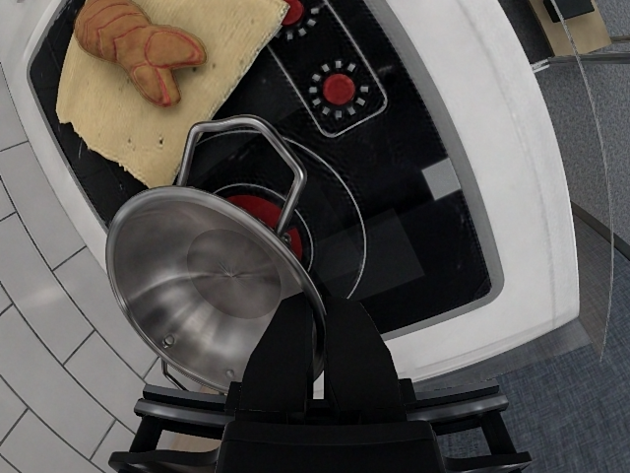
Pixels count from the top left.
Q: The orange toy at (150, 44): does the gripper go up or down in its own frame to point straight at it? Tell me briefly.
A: It's up.
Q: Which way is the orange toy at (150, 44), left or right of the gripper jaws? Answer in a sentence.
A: For alignment with the orange toy at (150, 44), the direction of travel is left.
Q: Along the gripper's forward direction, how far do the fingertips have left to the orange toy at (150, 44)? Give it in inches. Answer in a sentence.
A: The approach depth from the fingertips to the orange toy at (150, 44) is about 1.1 inches.
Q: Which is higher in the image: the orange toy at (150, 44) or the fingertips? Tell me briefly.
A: In the image, the orange toy at (150, 44) appears higher than the fingertips.
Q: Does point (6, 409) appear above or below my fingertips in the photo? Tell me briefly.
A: In the photo, point (6, 409) is below the fingertips.
